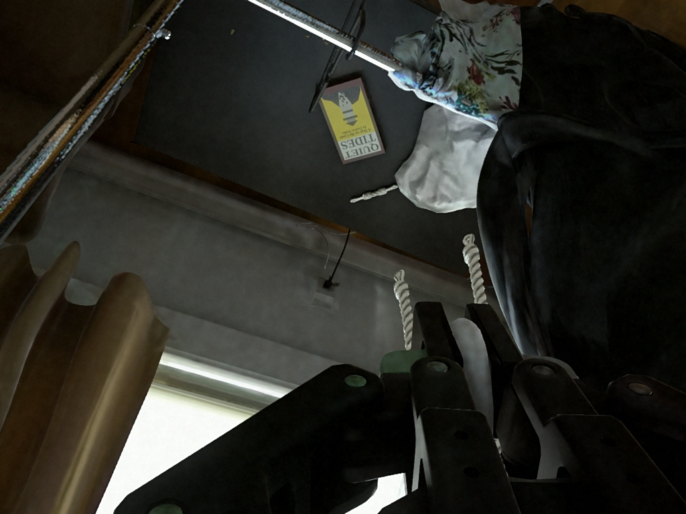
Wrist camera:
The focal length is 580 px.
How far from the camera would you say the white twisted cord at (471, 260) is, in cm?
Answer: 56.5 cm
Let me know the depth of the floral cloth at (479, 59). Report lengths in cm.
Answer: 84.8 cm
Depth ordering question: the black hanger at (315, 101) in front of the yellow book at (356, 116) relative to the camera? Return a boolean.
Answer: true
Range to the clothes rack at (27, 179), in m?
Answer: 0.351 m
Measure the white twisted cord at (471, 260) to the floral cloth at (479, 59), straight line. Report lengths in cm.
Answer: 41.5 cm
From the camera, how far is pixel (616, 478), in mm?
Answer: 86 mm
